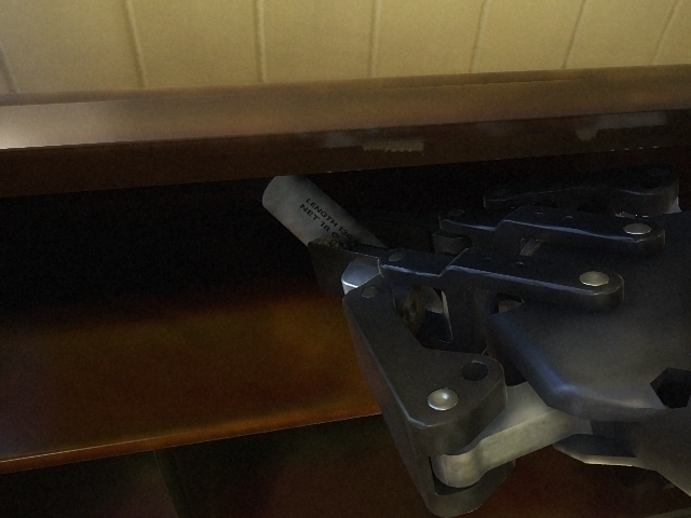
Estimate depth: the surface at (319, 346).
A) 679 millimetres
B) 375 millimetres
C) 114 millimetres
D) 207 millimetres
D)
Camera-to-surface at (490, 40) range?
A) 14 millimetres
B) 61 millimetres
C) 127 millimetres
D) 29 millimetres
C)
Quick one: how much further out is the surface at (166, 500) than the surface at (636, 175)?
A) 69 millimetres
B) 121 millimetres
B)
